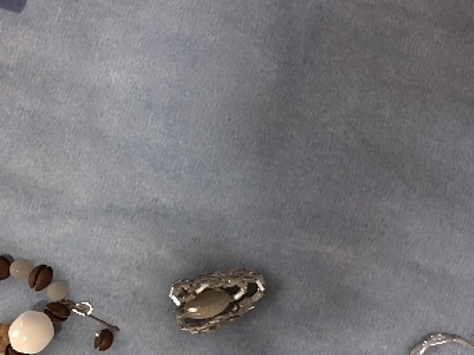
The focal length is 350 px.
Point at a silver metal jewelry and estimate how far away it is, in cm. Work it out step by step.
Position in the image: (212, 305)
Opposite edges: (174, 309), (263, 290)
Size in the image = √((263 - 174)² + (309 - 290)²) = 91 px
Physical size ≈ 4.2 cm
Depth = focal length · physical size / size in the image = 350 · 4.2 / 91 = 16.2 cm
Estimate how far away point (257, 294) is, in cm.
15.8
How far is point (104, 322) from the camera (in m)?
0.16
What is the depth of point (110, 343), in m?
0.16
